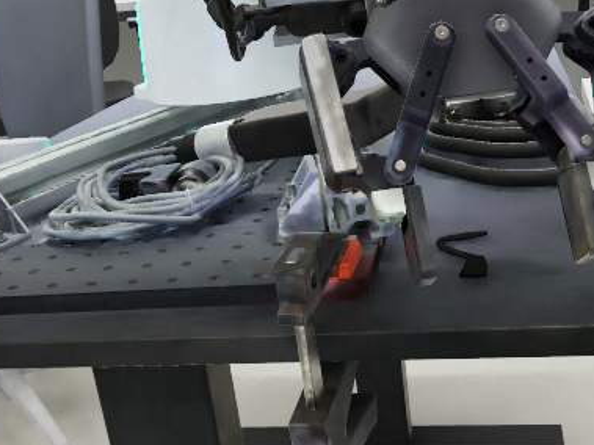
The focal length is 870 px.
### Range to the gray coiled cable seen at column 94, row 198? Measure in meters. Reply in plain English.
Estimated at 0.634 m.

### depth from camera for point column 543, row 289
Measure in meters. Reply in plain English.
Maybe 0.453 m.

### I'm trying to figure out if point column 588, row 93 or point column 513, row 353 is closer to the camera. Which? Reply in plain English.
Looks like point column 513, row 353.

